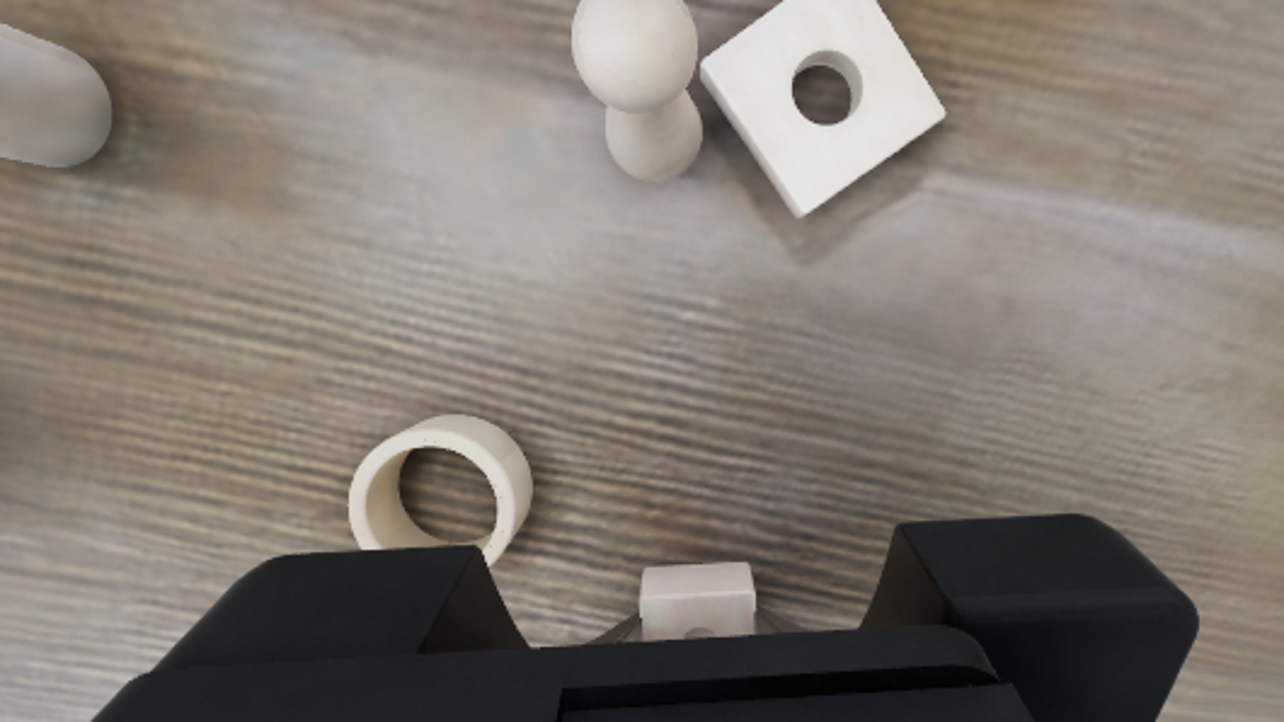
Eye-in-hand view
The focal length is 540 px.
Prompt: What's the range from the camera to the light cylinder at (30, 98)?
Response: around 0.117 metres

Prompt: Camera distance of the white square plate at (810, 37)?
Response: around 0.129 metres

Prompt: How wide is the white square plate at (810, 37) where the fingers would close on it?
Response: around 0.044 metres

